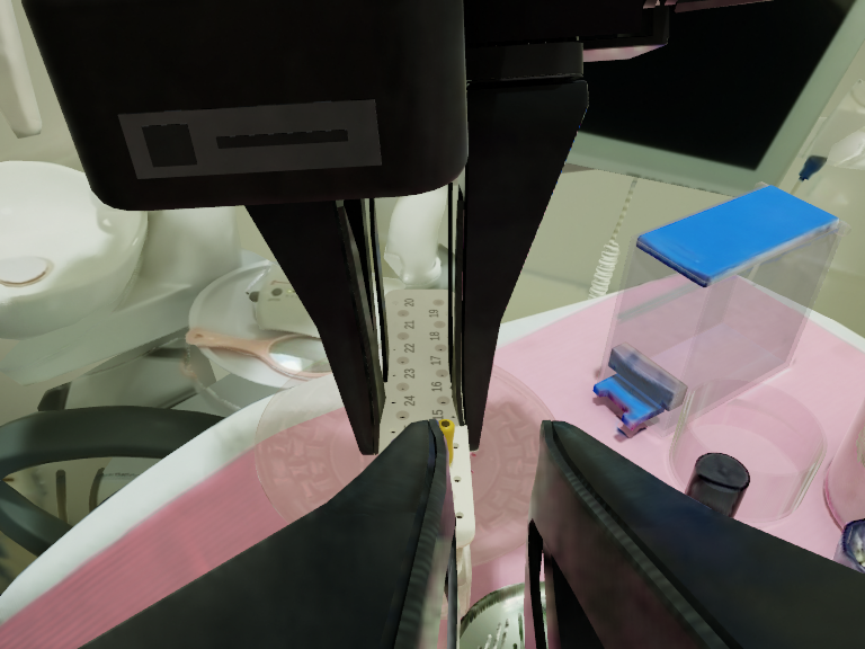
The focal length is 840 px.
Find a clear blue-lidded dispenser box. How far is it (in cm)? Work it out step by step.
Position in the image: (751, 308)
Edge pixels: (651, 429), (764, 183)
Size in the image = √((764 − 651)² + (429 − 183)²) = 271 px
Actual size ≈ 12.6 cm
Distance = focal length × actual size ÷ size in the image = 840 × 12.6 ÷ 271 = 39.1 cm
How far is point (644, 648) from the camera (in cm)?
5.0
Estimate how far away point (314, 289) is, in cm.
16.0
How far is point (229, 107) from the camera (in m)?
0.081
